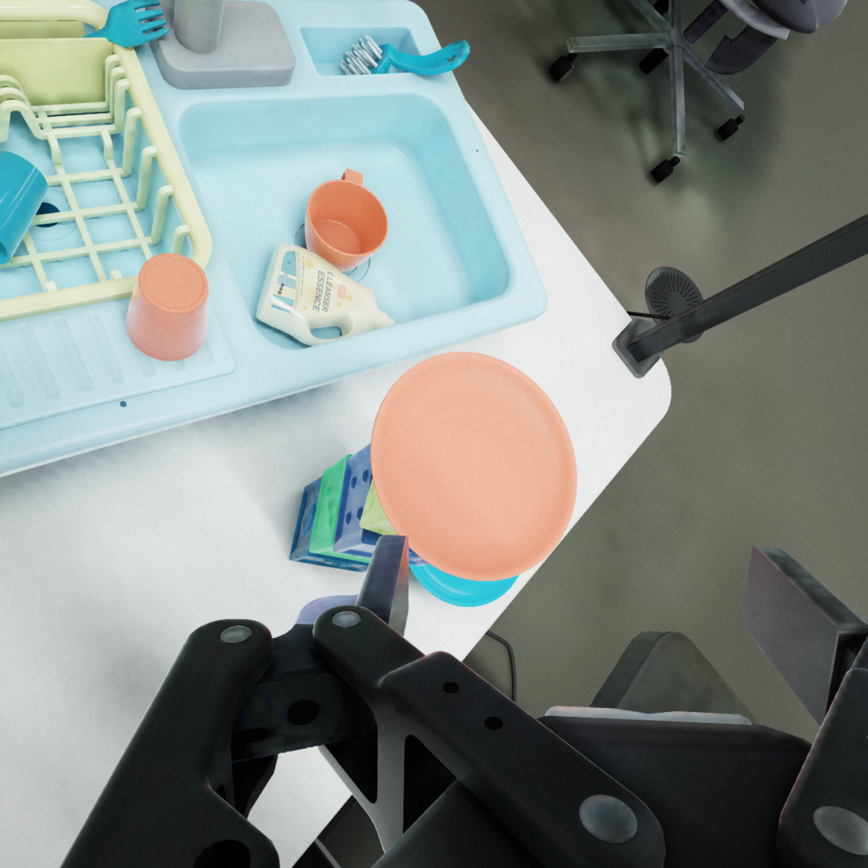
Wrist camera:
Q1. Tell me whether the orange cup at (158, 333) is above or below the gripper axis in the wrist view, and how far. Roughly is fine.
A1. It's 4 cm up.

Q2. Tell me whether the jaws would still fall short of the orange cup at (158, 333) once pushed 20 cm along their axis. Yes or no?
A2. no

Q3. How far vertically does the light yellow green drying rack at (34, 49) sit from the gripper's forward line, in the gripper's own frame? Roughly is fine.
A3. A correction of 19 cm up.

Q4. How much does the wrist need to advance for the fingertips to be even with the orange plate at (435, 431)? Roughly is fine.
A4. Still 10 cm.

